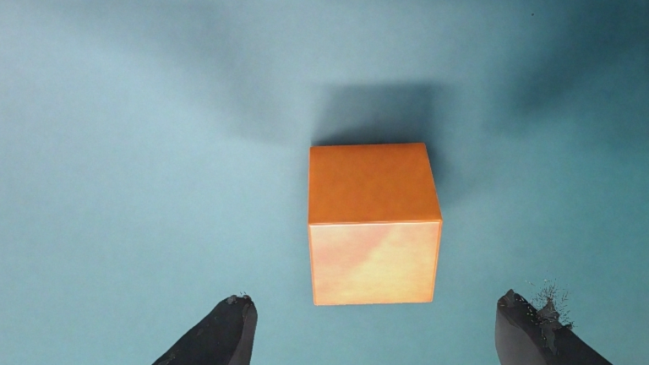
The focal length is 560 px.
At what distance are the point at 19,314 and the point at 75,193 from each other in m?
0.055

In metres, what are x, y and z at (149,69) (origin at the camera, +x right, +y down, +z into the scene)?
(-0.034, -0.022, 0.109)

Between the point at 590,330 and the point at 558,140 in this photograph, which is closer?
the point at 558,140

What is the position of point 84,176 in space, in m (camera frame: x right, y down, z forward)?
(-0.055, -0.001, 0.127)

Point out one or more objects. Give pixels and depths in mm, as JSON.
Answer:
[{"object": "orange block", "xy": [380, 260], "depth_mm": 109}]

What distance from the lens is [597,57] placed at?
10.8cm

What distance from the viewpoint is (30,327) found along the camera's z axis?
16.4 centimetres

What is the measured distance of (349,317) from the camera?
0.161 meters

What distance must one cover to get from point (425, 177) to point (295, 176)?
0.102 feet

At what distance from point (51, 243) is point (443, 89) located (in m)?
0.103

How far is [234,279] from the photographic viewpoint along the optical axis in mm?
150

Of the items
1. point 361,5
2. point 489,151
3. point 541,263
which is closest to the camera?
point 361,5

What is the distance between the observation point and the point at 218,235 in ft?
0.457

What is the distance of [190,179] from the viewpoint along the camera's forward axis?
0.419 feet

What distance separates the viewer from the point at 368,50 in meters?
0.107

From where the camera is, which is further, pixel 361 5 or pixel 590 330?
pixel 590 330

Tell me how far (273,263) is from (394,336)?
4.8cm

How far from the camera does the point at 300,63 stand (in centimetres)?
10.9
